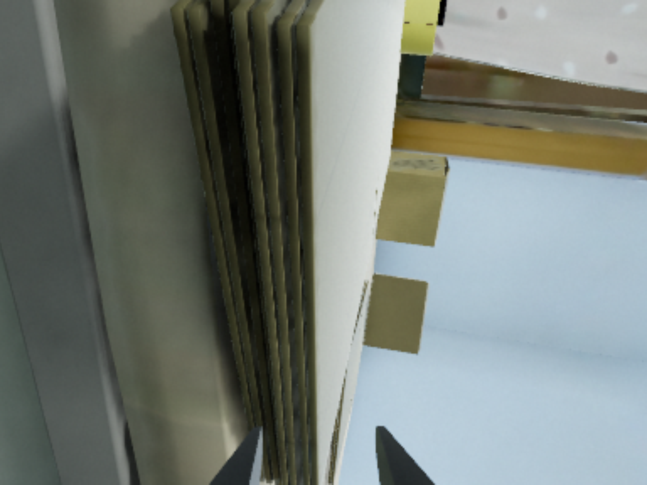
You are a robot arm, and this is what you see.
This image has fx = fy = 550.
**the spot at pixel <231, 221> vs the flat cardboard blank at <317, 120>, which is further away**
Farther: the spot at pixel <231, 221>

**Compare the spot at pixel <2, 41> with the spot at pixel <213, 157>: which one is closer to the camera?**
The spot at pixel <213, 157>, it seems.

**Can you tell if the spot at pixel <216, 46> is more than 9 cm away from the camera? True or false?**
true

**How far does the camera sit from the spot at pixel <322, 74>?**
It's 12 cm away.

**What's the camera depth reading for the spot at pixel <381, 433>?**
Roughly 12 cm from the viewpoint.

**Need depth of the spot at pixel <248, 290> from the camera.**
It's roughly 17 cm from the lens.

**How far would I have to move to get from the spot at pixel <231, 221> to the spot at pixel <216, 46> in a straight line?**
I get 5 cm.

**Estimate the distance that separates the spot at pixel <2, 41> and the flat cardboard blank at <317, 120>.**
Approximately 11 cm.

